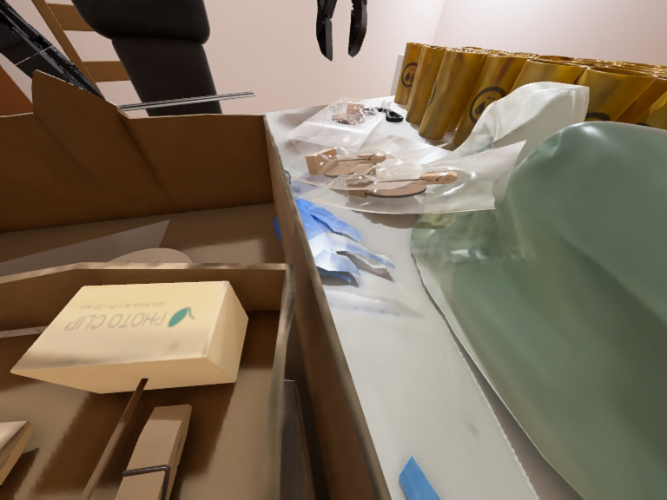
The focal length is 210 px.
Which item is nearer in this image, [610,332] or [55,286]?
[55,286]

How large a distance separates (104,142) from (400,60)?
1903 mm

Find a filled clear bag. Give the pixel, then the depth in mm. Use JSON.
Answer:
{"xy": [356, 168], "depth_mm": 223}

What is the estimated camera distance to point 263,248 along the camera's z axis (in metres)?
0.199

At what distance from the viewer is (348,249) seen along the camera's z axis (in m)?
0.194

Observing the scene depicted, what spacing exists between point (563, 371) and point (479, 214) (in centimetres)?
12.6

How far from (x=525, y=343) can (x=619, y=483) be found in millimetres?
58

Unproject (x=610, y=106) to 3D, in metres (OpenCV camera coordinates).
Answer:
(0.337, -0.175, 0.253)

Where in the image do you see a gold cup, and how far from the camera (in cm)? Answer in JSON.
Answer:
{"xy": [445, 105], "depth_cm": 39.6}

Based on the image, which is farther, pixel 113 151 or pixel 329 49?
pixel 329 49

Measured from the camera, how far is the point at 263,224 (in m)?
0.222

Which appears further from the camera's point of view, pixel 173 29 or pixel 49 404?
pixel 173 29

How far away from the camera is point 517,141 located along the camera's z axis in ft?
0.737

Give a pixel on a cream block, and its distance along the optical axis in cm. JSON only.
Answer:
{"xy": [179, 321], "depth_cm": 5.5}

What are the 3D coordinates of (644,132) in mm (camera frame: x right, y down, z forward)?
(172, -65, 114)

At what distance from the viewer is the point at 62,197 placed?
186mm

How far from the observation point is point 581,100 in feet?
0.704

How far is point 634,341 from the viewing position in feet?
0.319

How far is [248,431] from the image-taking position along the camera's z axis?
0.199 ft
